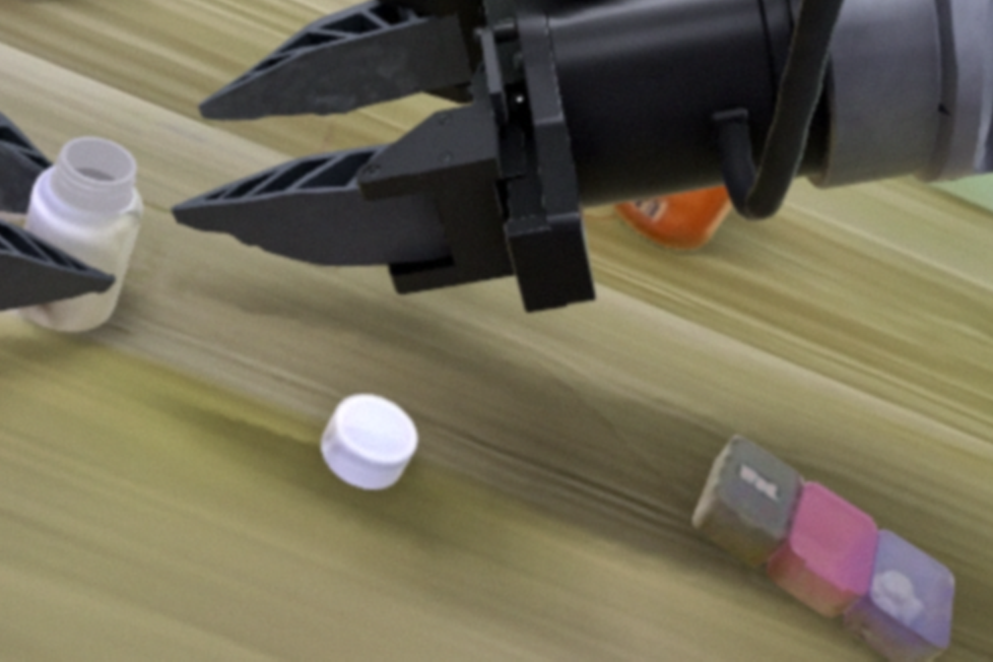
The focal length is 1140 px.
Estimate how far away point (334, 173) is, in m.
0.282
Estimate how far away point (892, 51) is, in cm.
25.2
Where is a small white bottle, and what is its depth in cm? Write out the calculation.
Pixel: (82, 224)
Edge pixels: (26, 221), (132, 247)
Span in pixels = √((132 − 26)² + (247 − 221)²) = 109 px
Real span ≈ 3.1 cm
Depth = focal length × real span / span in pixels = 1140 × 3.1 / 109 = 32.4 cm
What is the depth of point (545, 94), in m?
0.265
